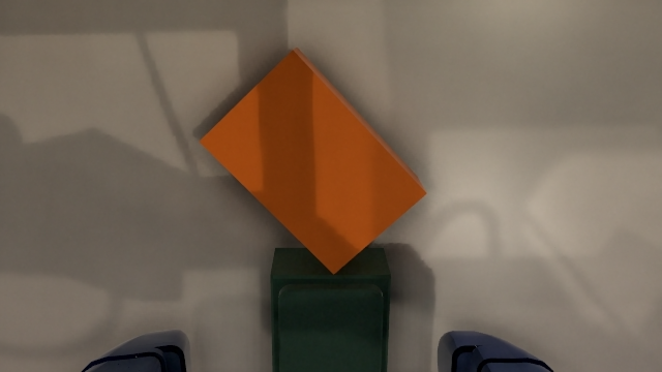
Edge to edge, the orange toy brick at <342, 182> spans 1.7 cm.
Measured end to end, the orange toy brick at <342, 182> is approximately 2.4 cm.
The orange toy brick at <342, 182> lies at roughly 7.3 cm from the camera.
